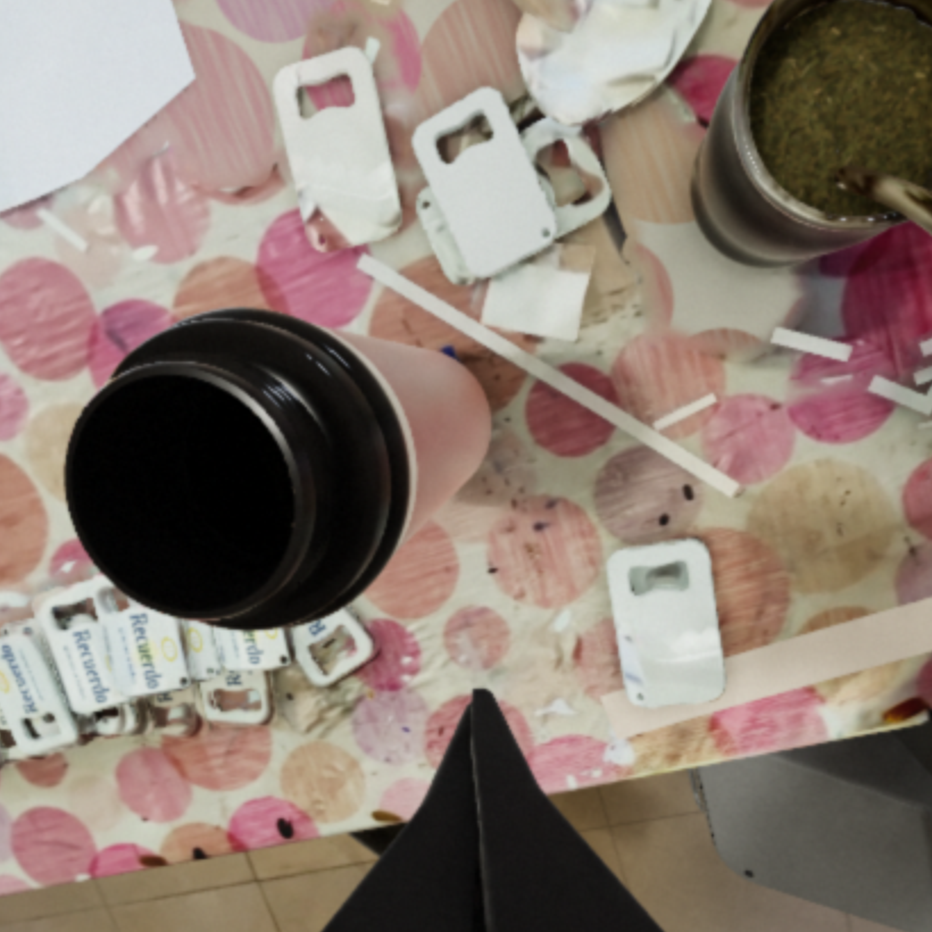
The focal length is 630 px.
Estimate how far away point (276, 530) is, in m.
0.21
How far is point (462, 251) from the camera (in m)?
0.29
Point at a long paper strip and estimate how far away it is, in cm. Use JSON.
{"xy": [762, 671], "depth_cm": 32.2}
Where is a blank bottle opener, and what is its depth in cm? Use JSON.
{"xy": [512, 219], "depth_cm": 28.7}
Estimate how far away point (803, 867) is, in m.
0.73
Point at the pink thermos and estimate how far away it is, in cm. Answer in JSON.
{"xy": [233, 453], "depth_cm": 20.3}
